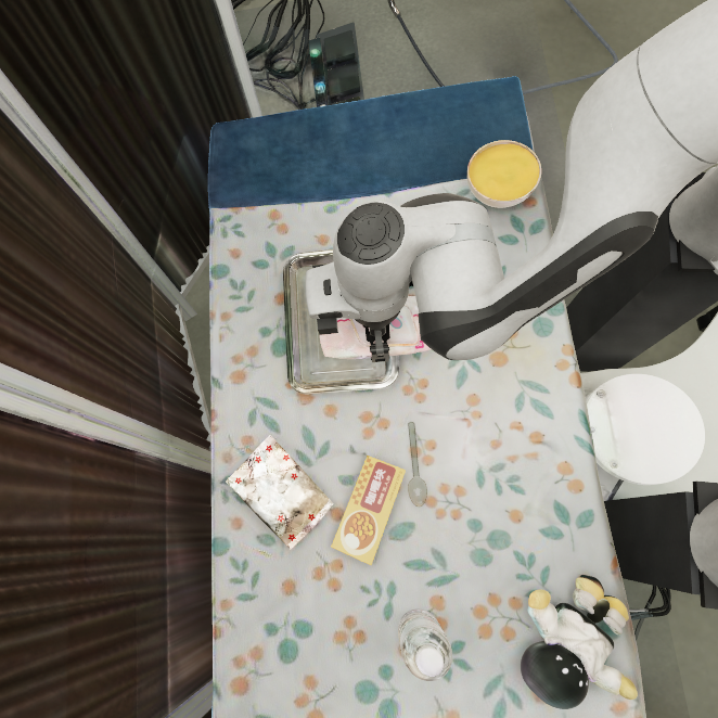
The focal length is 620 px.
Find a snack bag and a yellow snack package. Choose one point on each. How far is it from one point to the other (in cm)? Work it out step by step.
Snack bag: at (294, 502), depth ≈ 95.4 cm
Yellow snack package: at (371, 522), depth ≈ 93.6 cm
Gap across the image ≈ 11.9 cm
Depth gap = 95.4 - 93.6 = 1.8 cm
Straight-line distance = sqrt(gap across the image^2 + depth gap^2) = sqrt(11.9^2 + 1.8^2) = 12.0 cm
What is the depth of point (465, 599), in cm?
90.4
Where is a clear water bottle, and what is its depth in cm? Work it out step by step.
Location: (424, 628)
Edges: (401, 656), (445, 634)
Size in pixels = sqrt((445 - 401)^2 + (656 - 634)^2) = 49 px
Physical size ≈ 5.9 cm
Depth = focal length * physical size / size in pixels = 620 * 5.9 / 49 = 74.7 cm
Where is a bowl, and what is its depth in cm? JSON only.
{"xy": [496, 169], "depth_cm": 103.7}
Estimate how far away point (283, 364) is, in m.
1.054
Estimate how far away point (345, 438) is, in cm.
100.2
